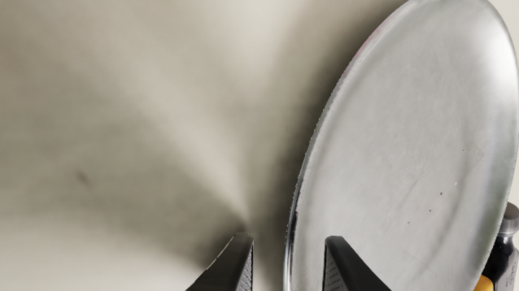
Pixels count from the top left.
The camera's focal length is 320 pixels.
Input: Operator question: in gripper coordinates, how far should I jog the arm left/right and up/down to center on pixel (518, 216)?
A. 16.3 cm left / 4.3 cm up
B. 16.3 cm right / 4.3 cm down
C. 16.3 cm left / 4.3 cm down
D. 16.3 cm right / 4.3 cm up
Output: B.
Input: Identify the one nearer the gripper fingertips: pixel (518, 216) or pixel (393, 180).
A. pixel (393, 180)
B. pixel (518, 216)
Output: A.
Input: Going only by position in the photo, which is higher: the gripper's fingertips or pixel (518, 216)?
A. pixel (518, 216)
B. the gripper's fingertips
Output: A.
